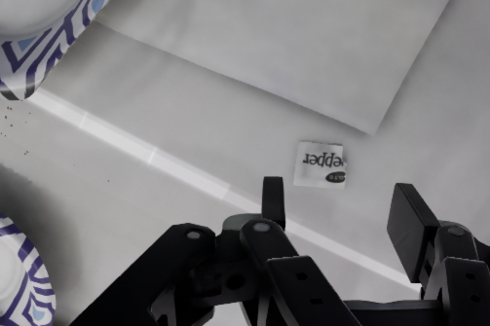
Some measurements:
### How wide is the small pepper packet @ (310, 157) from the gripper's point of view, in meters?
Approximately 0.026 meters

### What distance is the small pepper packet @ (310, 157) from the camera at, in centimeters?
Approximately 23.4 centimeters

